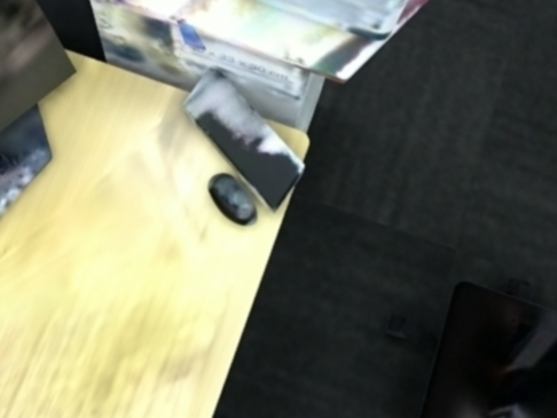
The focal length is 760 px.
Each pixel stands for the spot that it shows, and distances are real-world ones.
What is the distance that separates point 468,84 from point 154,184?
49.28 inches

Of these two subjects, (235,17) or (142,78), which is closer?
(235,17)

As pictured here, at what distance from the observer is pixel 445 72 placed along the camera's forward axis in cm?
223.1

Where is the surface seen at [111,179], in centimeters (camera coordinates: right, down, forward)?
(-28.0, -5.0, 128.3)

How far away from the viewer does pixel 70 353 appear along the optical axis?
3.932ft

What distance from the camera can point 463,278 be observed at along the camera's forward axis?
2060 mm

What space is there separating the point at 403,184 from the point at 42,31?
1.21 m

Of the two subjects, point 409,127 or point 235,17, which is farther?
point 409,127

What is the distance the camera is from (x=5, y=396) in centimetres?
117.2

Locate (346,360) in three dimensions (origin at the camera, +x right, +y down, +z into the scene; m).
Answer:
(0.176, 0.390, 1.971)

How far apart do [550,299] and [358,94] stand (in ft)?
2.54

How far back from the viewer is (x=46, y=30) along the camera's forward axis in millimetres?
1170

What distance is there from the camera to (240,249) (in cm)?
127.0

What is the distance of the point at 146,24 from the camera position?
124.4 centimetres

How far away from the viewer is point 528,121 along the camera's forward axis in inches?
87.00

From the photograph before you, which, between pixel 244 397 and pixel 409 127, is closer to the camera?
pixel 244 397

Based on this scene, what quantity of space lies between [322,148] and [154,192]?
3.019 feet

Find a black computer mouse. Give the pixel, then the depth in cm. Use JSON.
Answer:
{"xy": [220, 191], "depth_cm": 126.4}
